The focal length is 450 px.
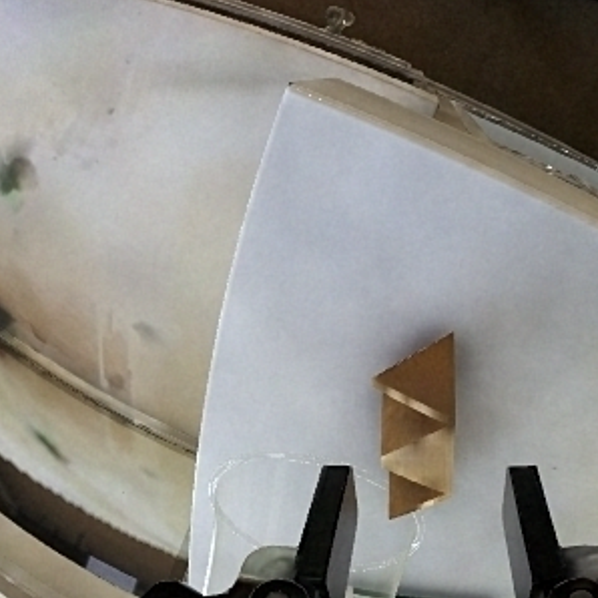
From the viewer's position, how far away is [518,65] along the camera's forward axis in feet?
2.97

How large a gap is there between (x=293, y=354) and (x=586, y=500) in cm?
13.5

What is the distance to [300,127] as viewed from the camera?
0.10m

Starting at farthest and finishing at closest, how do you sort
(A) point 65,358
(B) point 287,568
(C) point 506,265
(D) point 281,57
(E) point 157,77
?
1. (A) point 65,358
2. (E) point 157,77
3. (D) point 281,57
4. (C) point 506,265
5. (B) point 287,568

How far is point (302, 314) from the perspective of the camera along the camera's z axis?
12.9 centimetres

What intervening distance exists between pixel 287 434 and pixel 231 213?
24.2 centimetres

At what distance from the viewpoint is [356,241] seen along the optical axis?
0.371ft

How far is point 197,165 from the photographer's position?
1.146 feet

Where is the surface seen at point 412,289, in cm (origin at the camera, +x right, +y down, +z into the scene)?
(3.0, -0.2, 11.6)

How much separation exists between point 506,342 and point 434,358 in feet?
0.08

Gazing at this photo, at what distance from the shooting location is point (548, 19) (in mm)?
819

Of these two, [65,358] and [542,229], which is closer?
[542,229]

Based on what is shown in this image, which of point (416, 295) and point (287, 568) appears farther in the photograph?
point (416, 295)

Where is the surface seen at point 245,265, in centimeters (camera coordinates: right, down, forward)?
(-1.5, -0.9, 12.6)

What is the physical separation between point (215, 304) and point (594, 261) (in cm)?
35.2

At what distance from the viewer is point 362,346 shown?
12.9 centimetres

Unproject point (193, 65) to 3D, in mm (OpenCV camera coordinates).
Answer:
(-92, -173, 309)

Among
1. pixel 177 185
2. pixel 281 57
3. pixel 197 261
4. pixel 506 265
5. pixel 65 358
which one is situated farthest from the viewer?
pixel 65 358

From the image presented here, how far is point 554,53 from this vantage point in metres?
0.86

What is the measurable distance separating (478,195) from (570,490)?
0.13 meters

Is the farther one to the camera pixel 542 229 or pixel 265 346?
pixel 265 346

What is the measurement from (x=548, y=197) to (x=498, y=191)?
13mm

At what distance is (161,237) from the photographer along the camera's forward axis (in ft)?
1.29
